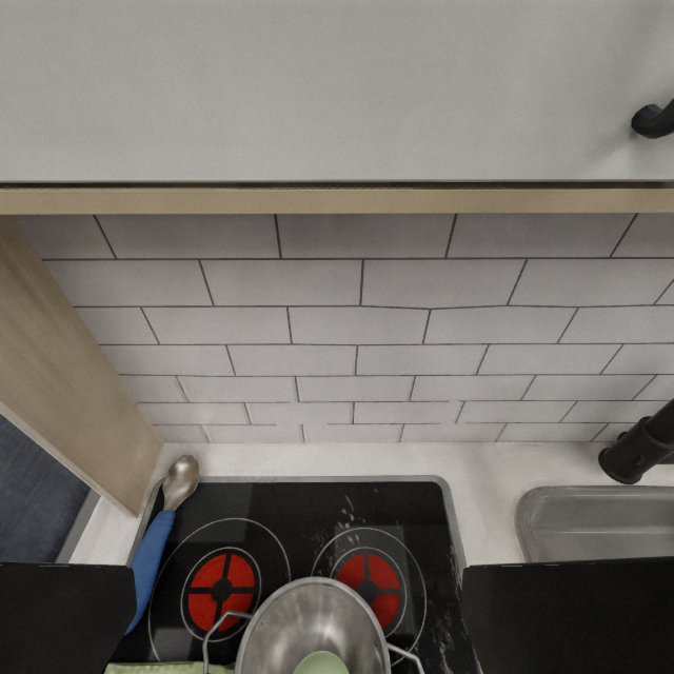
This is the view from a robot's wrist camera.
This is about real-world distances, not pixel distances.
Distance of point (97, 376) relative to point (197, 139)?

226 millimeters

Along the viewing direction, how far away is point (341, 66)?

101 millimeters

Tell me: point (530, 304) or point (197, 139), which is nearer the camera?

Point (197, 139)

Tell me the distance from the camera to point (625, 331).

263 millimeters

